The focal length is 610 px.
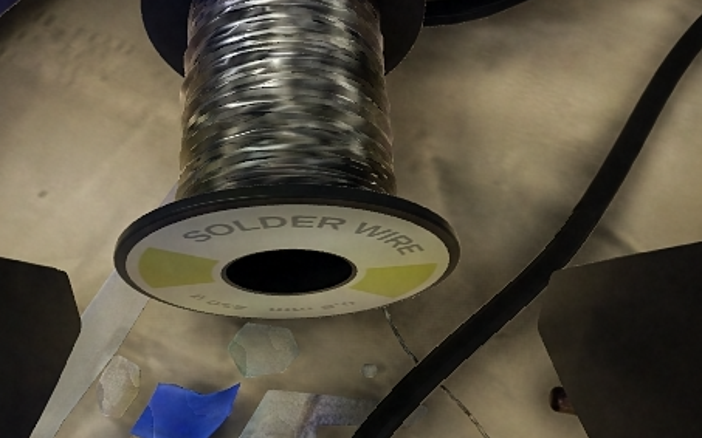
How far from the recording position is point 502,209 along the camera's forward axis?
139 mm

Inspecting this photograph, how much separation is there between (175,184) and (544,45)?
9.8 centimetres

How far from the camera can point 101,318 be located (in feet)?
0.396

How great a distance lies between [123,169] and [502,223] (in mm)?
87

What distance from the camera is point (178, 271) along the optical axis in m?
0.096

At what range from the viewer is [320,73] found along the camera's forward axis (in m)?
0.097

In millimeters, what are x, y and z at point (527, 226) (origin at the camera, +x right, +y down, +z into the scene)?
(39, 2, 138)

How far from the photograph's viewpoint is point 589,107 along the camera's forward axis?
15.2cm

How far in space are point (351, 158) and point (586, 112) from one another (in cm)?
8.2

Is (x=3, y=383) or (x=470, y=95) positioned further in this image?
(x=470, y=95)

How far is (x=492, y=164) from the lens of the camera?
0.144 meters

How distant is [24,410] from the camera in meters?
0.076

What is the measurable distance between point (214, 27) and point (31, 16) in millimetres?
84

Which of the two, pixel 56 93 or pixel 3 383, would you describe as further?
pixel 56 93

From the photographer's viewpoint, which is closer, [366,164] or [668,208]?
[366,164]

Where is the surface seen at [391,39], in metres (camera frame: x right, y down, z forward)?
(0.008, -0.037, 0.129)

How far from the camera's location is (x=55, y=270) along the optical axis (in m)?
0.085
